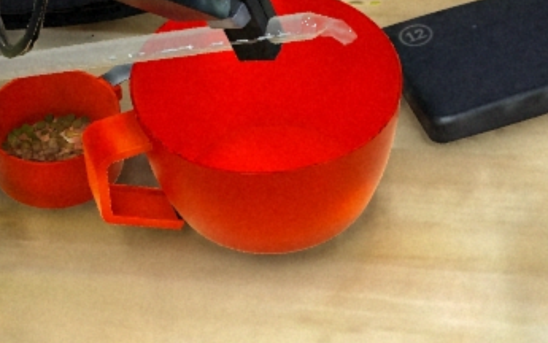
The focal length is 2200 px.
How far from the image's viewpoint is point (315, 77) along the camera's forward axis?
1.185 meters

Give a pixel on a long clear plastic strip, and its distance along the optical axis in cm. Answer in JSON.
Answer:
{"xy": [42, 65], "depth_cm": 109.4}

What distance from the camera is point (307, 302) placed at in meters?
1.114

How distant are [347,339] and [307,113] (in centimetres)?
15.3

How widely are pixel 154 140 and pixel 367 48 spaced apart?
0.135m

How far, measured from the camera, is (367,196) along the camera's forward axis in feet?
3.680

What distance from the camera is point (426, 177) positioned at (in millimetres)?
1173

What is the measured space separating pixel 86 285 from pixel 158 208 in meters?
0.057

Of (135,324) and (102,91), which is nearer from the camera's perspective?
(135,324)

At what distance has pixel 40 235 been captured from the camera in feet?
3.788

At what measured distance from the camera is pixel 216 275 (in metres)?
1.130

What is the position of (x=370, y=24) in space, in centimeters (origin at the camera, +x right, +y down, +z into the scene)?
(5.0, -7.6, 113.7)

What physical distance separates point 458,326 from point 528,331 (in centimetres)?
3.5

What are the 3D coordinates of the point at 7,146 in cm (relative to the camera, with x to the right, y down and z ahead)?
(-14.5, -1.3, 119.4)

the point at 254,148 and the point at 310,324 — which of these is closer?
the point at 310,324

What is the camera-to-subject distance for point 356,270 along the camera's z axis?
44.40 inches

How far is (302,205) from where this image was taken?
1.087 m

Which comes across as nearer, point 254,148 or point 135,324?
point 135,324
